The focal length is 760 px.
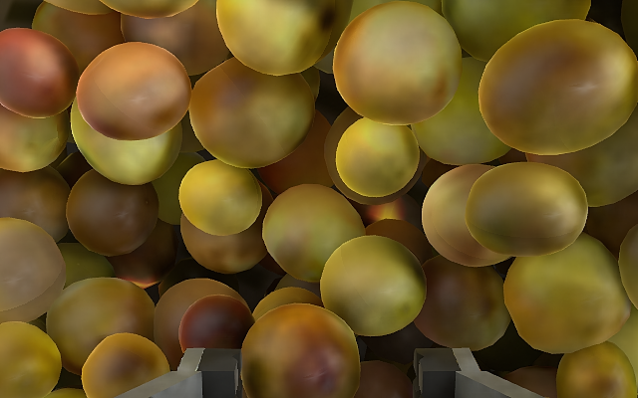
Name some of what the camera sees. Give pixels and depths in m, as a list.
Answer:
- oval olive-yellow fruit [556, 110]: 0.165 m

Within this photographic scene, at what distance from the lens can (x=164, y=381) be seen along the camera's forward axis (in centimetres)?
17.9

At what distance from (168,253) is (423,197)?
10.9cm

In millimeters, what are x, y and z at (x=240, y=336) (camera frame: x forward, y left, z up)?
(225, 23, -41)

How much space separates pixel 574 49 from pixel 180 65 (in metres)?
0.11

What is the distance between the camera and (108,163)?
24.1 cm

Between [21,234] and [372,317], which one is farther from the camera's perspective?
[21,234]

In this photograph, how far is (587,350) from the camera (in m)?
0.22

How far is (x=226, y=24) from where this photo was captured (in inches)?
8.41

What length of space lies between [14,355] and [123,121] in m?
0.08

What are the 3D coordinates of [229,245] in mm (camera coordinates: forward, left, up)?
(261, 31, -16)

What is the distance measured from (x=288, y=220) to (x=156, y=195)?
2.27 inches

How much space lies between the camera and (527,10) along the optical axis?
18.5 cm

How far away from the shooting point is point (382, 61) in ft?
0.62

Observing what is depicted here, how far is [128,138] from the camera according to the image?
8.57 inches

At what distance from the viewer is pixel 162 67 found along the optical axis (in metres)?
0.21

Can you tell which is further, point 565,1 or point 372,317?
point 372,317

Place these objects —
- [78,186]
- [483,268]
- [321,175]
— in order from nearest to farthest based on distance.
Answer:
[483,268] → [78,186] → [321,175]
